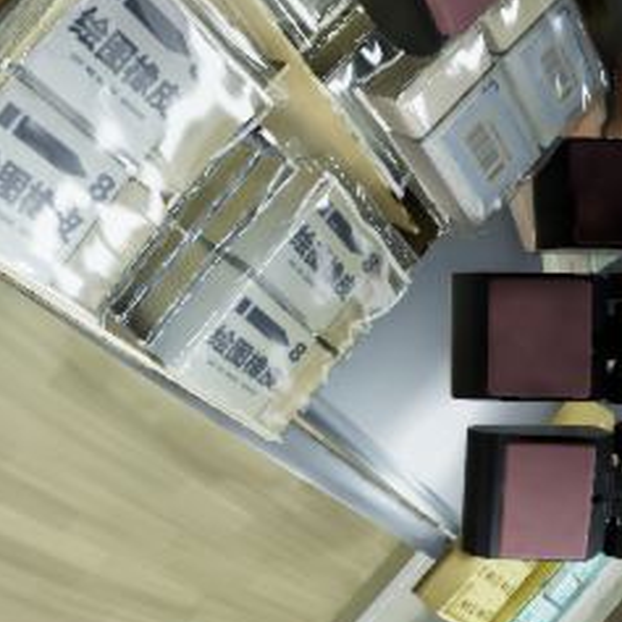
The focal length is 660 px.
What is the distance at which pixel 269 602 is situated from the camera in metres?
1.867

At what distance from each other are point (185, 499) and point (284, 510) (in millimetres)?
344

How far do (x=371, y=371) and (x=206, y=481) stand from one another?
1351 mm

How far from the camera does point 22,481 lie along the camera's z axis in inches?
47.34

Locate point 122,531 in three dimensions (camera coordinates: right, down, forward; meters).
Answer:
(-0.441, 0.498, 1.411)

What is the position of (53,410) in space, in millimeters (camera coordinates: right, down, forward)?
(-498, 181, 1194)

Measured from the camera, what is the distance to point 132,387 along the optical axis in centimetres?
128.6

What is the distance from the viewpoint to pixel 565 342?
122 mm

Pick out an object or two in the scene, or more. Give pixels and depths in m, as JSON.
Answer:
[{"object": "wrapped eraser pack", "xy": [523, 93], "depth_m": 0.122}, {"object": "packed white eraser", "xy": [284, 279], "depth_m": 0.131}]

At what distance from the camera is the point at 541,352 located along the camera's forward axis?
0.402 feet

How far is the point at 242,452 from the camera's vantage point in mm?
1546

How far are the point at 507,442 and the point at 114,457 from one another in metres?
1.316

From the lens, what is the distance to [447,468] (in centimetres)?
30.9

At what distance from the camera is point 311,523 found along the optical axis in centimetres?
182.5

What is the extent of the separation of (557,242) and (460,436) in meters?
0.182
